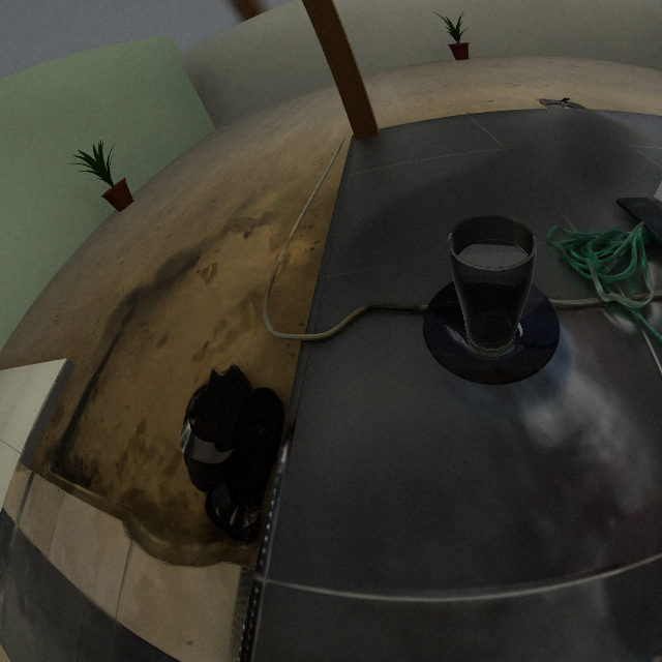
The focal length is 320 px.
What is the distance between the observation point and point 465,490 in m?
0.233

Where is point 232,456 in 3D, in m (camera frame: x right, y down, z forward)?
(-0.160, 0.203, 0.480)

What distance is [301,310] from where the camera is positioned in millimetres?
691

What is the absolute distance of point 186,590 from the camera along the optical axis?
1.036ft

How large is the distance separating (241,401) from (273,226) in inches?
26.64

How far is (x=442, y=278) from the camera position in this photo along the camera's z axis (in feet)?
1.322

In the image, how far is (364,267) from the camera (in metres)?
0.471

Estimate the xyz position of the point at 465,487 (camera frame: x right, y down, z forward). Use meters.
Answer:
(0.114, 0.133, 0.235)

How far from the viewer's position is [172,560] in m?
0.398

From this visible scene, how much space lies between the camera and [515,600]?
0.513 ft

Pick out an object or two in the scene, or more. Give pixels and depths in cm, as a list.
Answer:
- tangled green cord [628,242]: 29.4 cm
- drinking glass [498,287]: 21.6 cm

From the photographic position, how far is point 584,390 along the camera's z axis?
242mm

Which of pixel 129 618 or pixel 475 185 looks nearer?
pixel 129 618

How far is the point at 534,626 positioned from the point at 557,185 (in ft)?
2.135

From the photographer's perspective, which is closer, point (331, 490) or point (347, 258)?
point (331, 490)

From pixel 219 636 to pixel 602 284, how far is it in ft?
2.137

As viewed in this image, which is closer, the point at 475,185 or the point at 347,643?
the point at 347,643

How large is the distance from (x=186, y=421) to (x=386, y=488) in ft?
1.421
